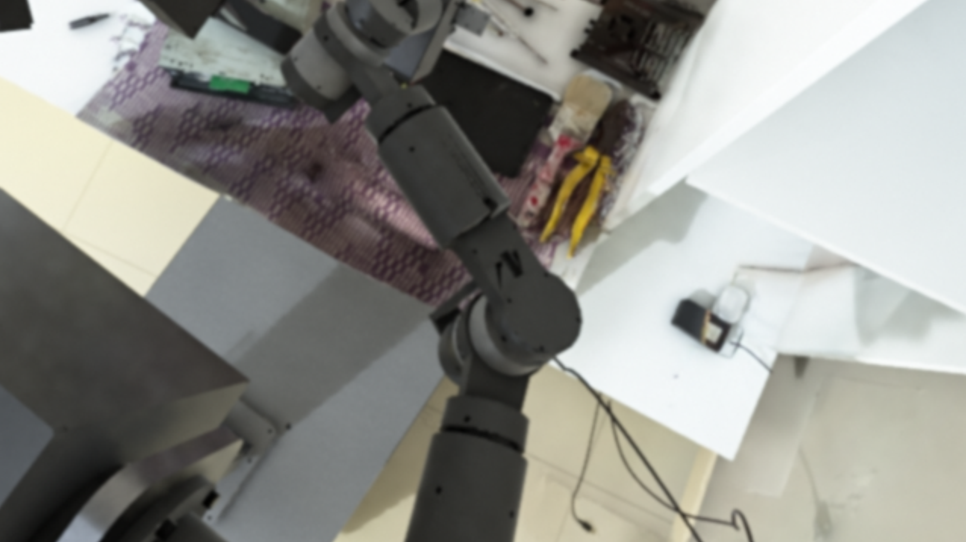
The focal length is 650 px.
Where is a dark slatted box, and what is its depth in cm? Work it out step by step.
Position in the image: (623, 31)
Edge pixels: (614, 78), (650, 4)
Apparent span = √((650 − 614)² + (78 − 4)²) = 82 px
True span ≈ 10.2 cm
Depth = focal length × true span ÷ apparent span = 650 × 10.2 ÷ 82 = 80.9 cm
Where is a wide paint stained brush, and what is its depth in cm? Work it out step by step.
Position in the image: (573, 130)
Edge pixels: (522, 225), (596, 77)
Apparent span = √((596 − 522)² + (225 − 77)²) = 165 px
True span ≈ 20.9 cm
Depth = focal length × true span ÷ apparent span = 650 × 20.9 ÷ 165 = 82.3 cm
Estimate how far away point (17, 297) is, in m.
0.381
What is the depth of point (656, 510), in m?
1.381
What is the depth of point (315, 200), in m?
0.821
